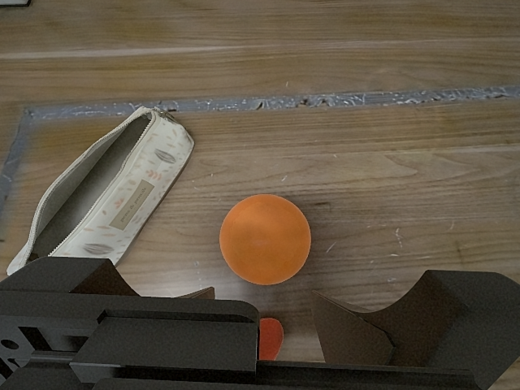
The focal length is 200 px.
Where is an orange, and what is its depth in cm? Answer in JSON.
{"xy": [266, 251], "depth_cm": 13.4}
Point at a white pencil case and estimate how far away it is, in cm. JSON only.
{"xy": [106, 222], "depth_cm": 17.8}
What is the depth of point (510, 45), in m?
0.28
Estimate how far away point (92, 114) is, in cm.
25.2
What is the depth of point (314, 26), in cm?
29.0
